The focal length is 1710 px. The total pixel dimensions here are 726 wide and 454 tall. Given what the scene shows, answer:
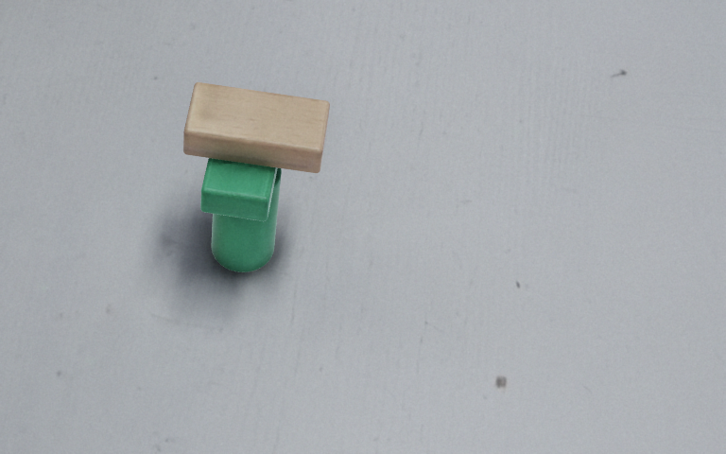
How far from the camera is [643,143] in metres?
0.894

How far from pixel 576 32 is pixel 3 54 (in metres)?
0.307

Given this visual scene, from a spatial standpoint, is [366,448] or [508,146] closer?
[366,448]

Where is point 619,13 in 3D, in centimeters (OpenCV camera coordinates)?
(14.2, -11.8, 94.9)

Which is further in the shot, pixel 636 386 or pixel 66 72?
pixel 66 72

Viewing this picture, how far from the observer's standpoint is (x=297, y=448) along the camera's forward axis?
2.513ft

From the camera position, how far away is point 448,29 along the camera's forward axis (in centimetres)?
92.9

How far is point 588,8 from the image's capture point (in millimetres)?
949

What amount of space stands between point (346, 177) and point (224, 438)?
16.2cm

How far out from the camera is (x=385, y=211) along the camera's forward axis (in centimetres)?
85.1

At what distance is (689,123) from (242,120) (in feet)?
0.893

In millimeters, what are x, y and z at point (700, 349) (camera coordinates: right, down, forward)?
(161, 59, 819)

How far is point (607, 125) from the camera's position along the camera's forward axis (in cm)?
89.9

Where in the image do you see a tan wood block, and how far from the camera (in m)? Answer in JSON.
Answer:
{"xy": [255, 128], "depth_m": 0.751}

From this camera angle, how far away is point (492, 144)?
0.883m

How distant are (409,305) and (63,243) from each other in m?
0.168

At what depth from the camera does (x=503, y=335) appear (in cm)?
81.3

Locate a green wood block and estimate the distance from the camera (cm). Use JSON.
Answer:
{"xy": [238, 190], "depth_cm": 75.0}

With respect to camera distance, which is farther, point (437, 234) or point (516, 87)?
point (516, 87)
